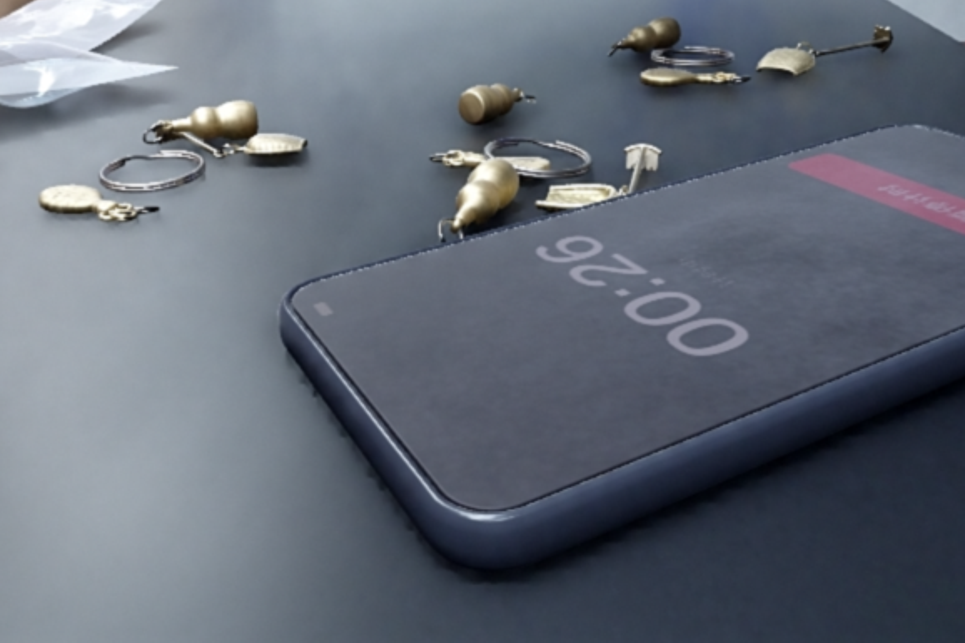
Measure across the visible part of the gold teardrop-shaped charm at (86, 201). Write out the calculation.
True span ≈ 2.9 cm
Endpoints: (40, 194), (148, 212)
Span in pixels = √((148 − 40)² + (212 − 194)²) = 109 px
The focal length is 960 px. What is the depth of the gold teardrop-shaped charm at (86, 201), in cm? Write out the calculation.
Depth = focal length × true span ÷ span in pixels = 960 × 2.9 ÷ 109 = 25.5 cm
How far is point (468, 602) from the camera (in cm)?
11.6
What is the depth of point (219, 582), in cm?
12.2
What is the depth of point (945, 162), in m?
0.212
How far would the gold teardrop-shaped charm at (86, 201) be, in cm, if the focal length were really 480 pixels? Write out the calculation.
Depth = focal length × true span ÷ span in pixels = 480 × 2.9 ÷ 109 = 12.8 cm
